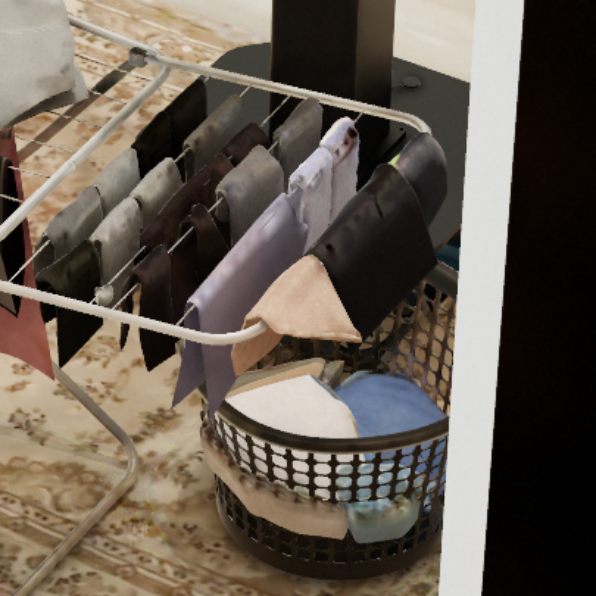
<question>Guess how far the black laundry basket @ (278,555) is from the lens. (in meters) A rough figure will do. Return JSON.</question>
<answer>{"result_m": 5.2}</answer>
<question>Report the depth value at the black cloth @ (389,258). (in meters) A rough figure will do. Return JSON.</question>
<answer>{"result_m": 4.5}</answer>
<question>Q: distance between the dark gray cloth @ (417,156) and point (540,162)? (in meters) A rough figure will do. Return JSON.</question>
<answer>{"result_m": 1.4}</answer>
<question>Which is closer to where the photo was taken from, the dark gray cloth @ (417,156) or point (143,84)? Return JSON.</question>
<answer>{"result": "dark gray cloth @ (417,156)"}</answer>
<question>Is point (140,323) further back in the scene than point (540,162)? Return JSON.</question>
<answer>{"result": true}</answer>
<question>Depth reading at point (498,486)? (in meters) A rough figure will do. Return JSON.</question>
<answer>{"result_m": 3.4}</answer>
<question>Find the real distance, not the image one, between point (431,334) and point (143,84). (in meters) A rough figure will do. Return JSON.</question>
<answer>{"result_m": 1.0}</answer>
